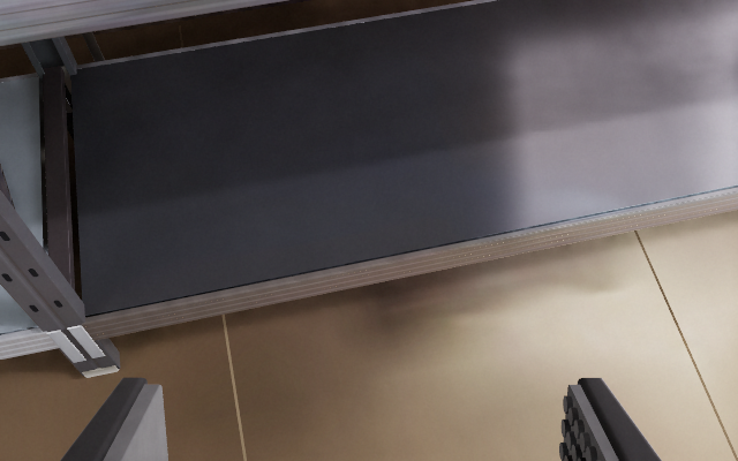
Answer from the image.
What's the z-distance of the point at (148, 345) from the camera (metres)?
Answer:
1.091 m.
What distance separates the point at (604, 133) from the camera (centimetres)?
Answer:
107.0 cm.
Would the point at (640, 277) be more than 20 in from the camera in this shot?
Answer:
Yes.
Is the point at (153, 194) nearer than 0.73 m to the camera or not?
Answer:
No.
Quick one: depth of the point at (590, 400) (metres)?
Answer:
0.140 m.
